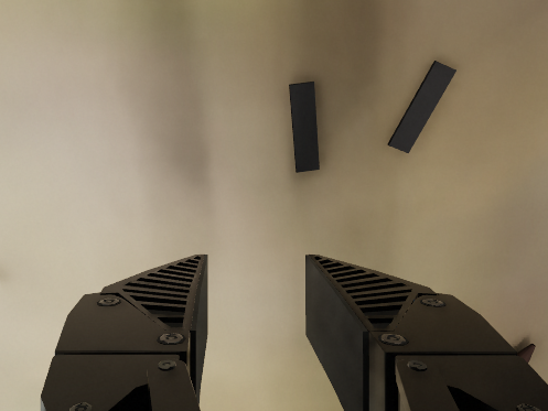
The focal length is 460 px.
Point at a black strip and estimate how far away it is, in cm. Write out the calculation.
Location: (308, 116)
Endpoints: (301, 82), (308, 170)
Size in pixels = √((308 - 301)² + (170 - 82)²) = 88 px
Actual size ≈ 3.8 cm
Depth = focal length × actual size / size in pixels = 460 × 3.8 / 88 = 19.9 cm
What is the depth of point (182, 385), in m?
0.07
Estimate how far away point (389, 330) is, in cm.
9.4
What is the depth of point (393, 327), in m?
0.10
